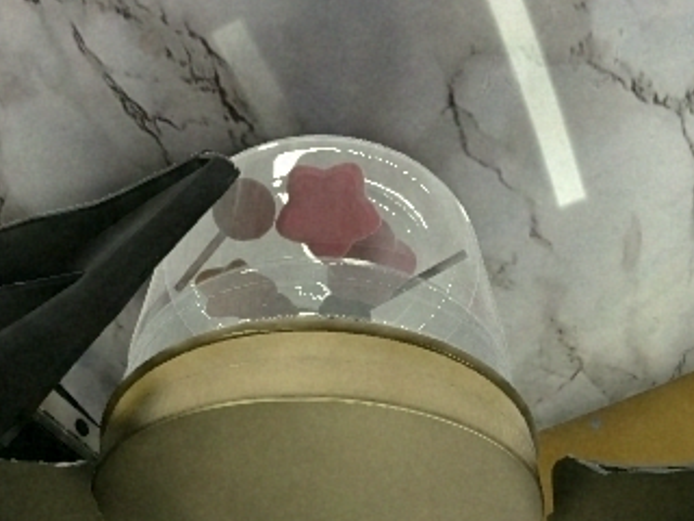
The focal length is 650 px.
Q: How far back from the gold round lid at [235, 446] is pixel [70, 35] along the optical axis (cm)? A rough figure will do. Return JSON.
A: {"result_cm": 4}
Q: Is pixel [146, 248] less than 26 cm away from where the picture was taken? Return JSON.
A: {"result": true}
Q: What is the distance between the camera and pixel [352, 333] (cm)? A rough figure will do. Return JSON.
A: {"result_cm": 10}
Q: depth check: pixel [96, 441] vs pixel [517, 94], which is farther
Return JSON.
A: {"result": "pixel [96, 441]"}
Q: Are the camera and pixel [610, 268] separated by more than 40 cm? Return JSON.
A: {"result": false}
Q: Depth to pixel [150, 391], please. In cm, please. A rough figure will do. Return JSON.
A: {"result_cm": 10}
